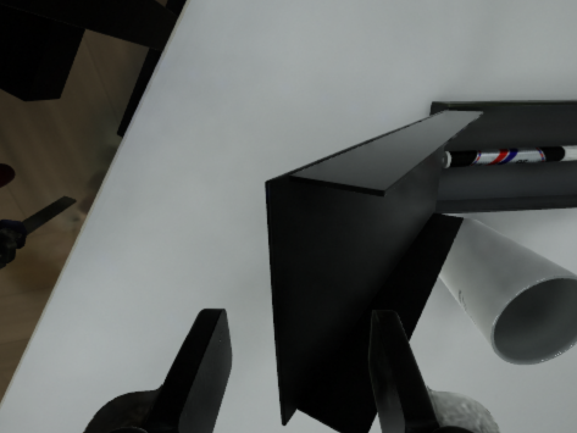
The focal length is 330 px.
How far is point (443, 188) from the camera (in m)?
0.335
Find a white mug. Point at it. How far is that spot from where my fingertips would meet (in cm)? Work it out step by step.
Where the fingertips would meet: at (299, 330), depth ~ 10.2 cm
White mug: at (542, 294), depth ~ 29.9 cm
Ahead = object depth - fingertip depth = 29.9 - 10.2 = 19.7 cm
Right of the fingertips ~ 21.0 cm
Down from the fingertips ~ 2.6 cm
Straight-line distance = sqrt(ahead**2 + right**2 + down**2) = sqrt(19.7**2 + 21.0**2 + 2.6**2) = 28.9 cm
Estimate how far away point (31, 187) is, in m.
0.978
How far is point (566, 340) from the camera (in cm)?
26.9
